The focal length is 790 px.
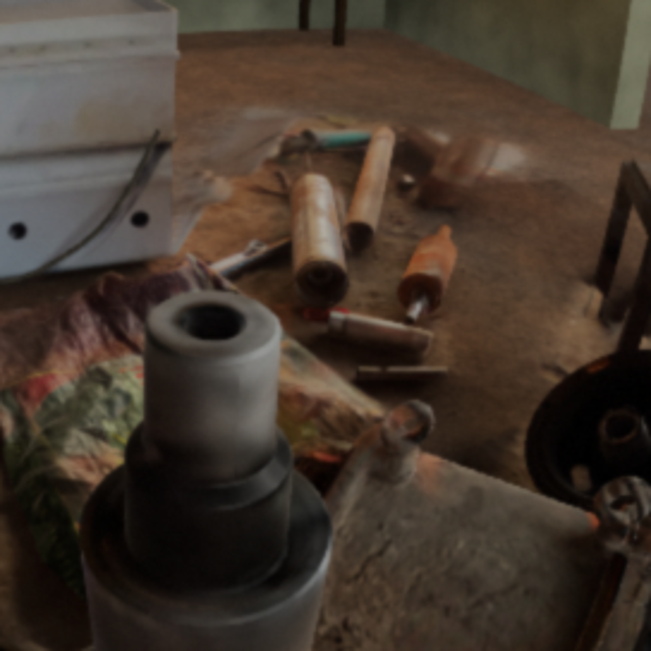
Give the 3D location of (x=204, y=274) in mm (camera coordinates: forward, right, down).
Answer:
(1376, -213, -91)

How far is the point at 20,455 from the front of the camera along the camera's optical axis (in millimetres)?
983

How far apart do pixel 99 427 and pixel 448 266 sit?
0.719 m

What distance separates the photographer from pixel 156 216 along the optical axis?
4.765 ft

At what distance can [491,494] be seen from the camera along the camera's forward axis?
60.2 cm

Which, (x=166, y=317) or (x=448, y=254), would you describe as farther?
(x=448, y=254)

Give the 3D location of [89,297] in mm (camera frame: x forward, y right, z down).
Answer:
(1289, -398, -47)

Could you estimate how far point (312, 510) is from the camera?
0.382 feet

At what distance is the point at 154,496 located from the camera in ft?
0.314

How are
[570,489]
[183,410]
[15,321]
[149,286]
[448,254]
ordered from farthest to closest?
[448,254], [149,286], [15,321], [570,489], [183,410]

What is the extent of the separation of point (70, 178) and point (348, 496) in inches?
38.06

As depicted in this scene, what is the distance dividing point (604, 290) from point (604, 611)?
100.7 cm

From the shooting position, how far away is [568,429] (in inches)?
40.88

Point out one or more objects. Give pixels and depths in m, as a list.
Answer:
- motor casing (479,580): 0.542 m
- white plastic box (49,202): 1.345 m

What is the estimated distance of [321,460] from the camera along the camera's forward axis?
2.173 feet

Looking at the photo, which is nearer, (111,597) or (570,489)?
(111,597)

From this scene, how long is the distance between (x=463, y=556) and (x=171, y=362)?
508 millimetres

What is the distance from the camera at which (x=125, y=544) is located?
0.108 metres
